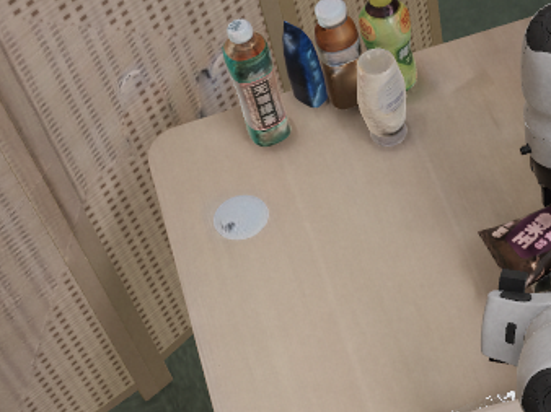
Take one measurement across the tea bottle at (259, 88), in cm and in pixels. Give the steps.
Physical size ≈ 5.4 cm
Endpoints: (238, 96), (276, 83)
Size in pixels = √((276 - 238)² + (96 - 83)²) = 40 px
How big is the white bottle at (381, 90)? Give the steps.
Physical size ≈ 12.4 cm
Endpoints: (381, 48), (381, 136)
Size in pixels = 136 - 48 = 88 px
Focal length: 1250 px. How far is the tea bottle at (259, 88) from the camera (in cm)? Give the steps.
Depth = focal length × physical size / size in pixels = 1250 × 5.4 / 40 = 168.8 cm
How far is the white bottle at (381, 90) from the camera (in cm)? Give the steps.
Depth = focal length × physical size / size in pixels = 1250 × 12.4 / 88 = 176.1 cm
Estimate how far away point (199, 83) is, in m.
2.04
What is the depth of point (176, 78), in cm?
199.4
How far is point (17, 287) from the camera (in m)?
2.00
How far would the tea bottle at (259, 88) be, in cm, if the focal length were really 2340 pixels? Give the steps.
Depth = focal length × physical size / size in pixels = 2340 × 5.4 / 40 = 315.9 cm
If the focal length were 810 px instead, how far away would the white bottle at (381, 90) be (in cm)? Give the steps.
Depth = focal length × physical size / size in pixels = 810 × 12.4 / 88 = 114.1 cm
